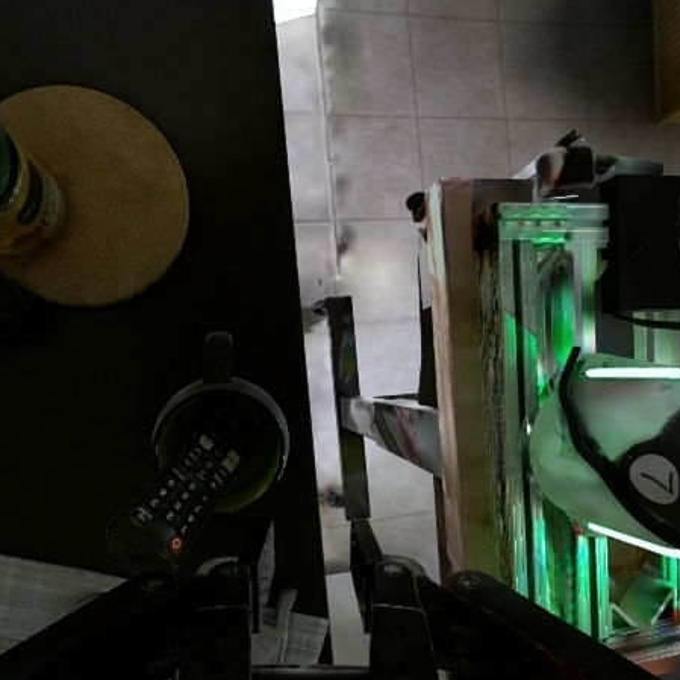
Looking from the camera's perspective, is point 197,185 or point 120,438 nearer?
point 120,438

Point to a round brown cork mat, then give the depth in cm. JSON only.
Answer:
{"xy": [120, 202], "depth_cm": 33.0}

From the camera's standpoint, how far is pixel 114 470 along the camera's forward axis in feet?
1.007

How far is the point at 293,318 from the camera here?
365 mm

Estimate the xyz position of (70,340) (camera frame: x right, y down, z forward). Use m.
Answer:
(-0.244, 0.004, 0.313)

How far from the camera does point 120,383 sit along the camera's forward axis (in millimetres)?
318

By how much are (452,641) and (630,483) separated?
0.279 metres

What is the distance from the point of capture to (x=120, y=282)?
1.054 feet

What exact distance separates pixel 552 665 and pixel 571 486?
1.067ft

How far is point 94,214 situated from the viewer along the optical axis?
32.3cm

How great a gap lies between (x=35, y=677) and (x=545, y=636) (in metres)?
0.098

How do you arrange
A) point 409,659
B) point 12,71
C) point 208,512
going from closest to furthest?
point 409,659 → point 208,512 → point 12,71

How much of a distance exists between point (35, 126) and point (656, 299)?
611mm

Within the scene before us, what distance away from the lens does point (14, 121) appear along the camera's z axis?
1.042 ft

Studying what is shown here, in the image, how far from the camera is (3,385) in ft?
0.968

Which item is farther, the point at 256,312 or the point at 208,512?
the point at 256,312

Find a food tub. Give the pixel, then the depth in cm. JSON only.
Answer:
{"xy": [26, 229], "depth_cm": 28.0}

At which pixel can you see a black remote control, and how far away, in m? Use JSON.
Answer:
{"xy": [177, 485], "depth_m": 0.205}

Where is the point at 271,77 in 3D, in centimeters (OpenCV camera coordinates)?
(-6.9, -24.0, 38.8)

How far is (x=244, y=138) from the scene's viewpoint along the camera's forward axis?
1.230ft
